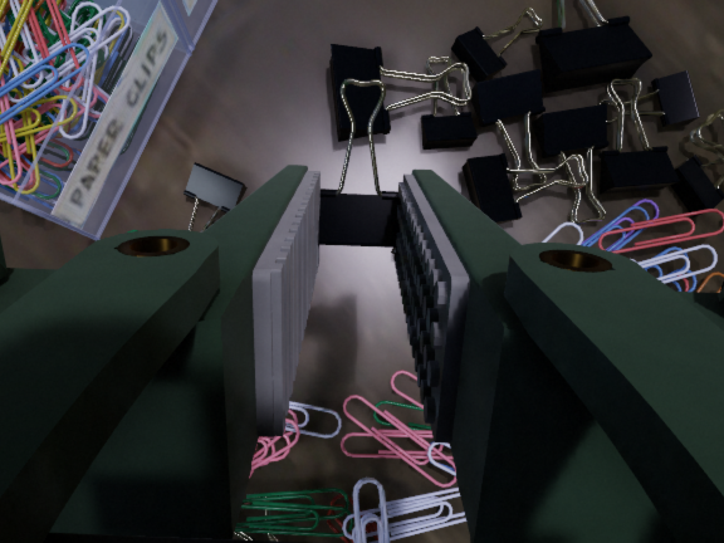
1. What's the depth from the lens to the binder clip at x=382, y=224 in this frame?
4.8 inches
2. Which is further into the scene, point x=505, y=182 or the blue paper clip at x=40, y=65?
Point x=505, y=182
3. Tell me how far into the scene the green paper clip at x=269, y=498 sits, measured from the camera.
7.1 inches
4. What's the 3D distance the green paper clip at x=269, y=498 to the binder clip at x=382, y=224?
4.4 inches
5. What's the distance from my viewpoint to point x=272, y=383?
2.4 inches
